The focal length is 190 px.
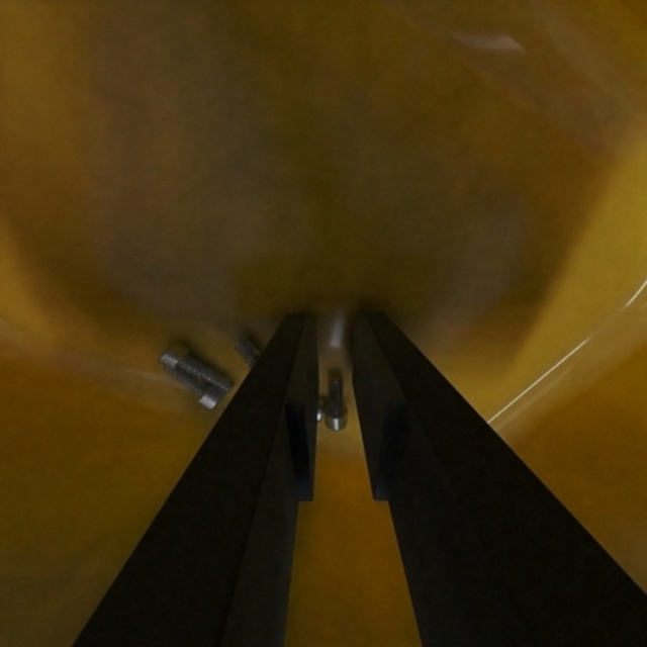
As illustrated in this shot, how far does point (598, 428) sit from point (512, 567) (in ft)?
0.302

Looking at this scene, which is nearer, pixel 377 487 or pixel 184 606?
pixel 184 606

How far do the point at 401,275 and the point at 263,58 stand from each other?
6.0 centimetres

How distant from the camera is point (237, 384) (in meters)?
0.079

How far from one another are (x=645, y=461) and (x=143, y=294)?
15.8 cm

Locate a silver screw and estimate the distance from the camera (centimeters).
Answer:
(339, 422), 7.3 centimeters

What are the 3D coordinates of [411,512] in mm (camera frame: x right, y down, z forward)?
(13, 27, 28)

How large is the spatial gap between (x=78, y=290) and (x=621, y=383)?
178 mm

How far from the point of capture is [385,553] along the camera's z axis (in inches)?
2.75

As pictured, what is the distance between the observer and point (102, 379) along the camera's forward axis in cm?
7.3

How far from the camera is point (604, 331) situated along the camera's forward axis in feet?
0.214

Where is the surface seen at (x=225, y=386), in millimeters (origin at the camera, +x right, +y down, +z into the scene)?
(-37, 24, 74)

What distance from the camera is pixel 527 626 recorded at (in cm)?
1.2

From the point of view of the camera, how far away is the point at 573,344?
0.226 feet

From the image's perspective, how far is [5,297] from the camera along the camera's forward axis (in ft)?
0.214

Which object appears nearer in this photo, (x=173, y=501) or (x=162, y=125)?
(x=173, y=501)

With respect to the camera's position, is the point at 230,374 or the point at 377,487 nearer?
the point at 377,487

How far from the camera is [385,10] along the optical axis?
39 mm
